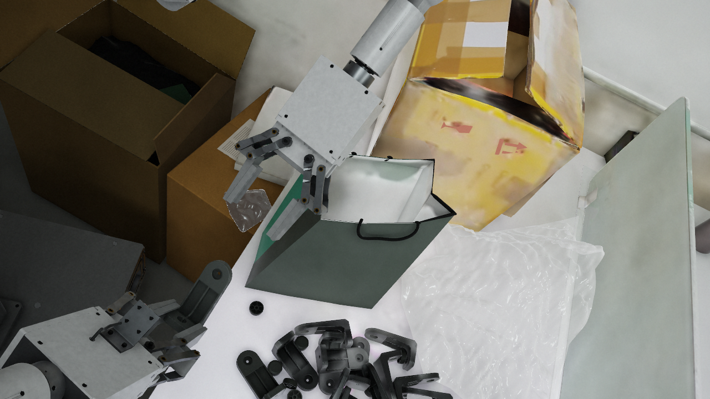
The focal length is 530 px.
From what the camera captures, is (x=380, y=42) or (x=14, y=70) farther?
(x=14, y=70)

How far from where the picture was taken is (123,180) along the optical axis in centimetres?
135.8

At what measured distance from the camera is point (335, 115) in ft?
2.021

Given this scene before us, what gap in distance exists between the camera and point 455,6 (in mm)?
928

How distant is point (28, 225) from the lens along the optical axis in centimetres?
116.4

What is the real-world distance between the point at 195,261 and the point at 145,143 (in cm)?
40.4

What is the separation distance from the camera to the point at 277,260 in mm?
816

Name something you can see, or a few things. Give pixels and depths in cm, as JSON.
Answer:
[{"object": "dark grey plastic bracket", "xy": [207, 287], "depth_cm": 64.0}, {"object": "black bracket", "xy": [373, 334], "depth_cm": 86.7}, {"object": "bubble wrap sheet", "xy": [497, 351], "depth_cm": 89.2}]

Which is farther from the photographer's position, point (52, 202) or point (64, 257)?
point (52, 202)

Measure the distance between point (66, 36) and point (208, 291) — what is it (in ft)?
3.711

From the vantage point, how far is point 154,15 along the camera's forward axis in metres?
1.486

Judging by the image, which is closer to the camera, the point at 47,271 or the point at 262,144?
the point at 262,144

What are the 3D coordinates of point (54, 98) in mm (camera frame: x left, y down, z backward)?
(714, -241, -1268)

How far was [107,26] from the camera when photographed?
157.5cm

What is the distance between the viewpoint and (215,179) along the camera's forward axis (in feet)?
4.290

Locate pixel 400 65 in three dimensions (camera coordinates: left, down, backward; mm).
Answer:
(-91, -269, -1073)

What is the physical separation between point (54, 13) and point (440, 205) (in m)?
1.190

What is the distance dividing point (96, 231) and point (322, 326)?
1093 mm
